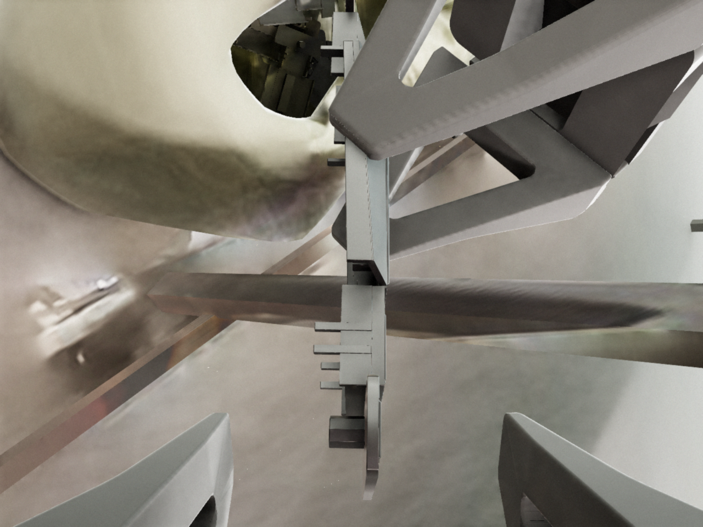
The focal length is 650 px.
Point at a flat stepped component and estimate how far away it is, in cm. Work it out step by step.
Pixel: (355, 381)
Edges: (346, 448), (357, 146)
Apparent size = √((357 - 346)² + (448 - 146)²) = 302 px
Physical size ≈ 5.9 cm
Distance from the camera = focal length · physical size / apparent size = 650 · 5.9 / 302 = 12.7 cm
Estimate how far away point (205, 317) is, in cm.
73.6
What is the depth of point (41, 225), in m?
0.73
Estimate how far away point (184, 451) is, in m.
0.09
